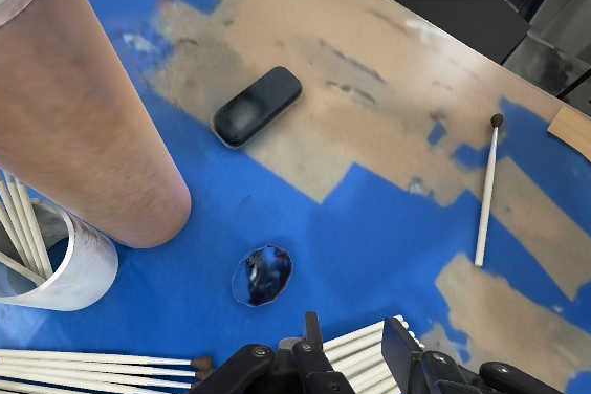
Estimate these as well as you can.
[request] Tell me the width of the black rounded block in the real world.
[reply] ~5.1 cm
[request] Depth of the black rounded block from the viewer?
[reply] ~34.0 cm
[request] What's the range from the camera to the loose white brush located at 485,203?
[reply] ~31.6 cm
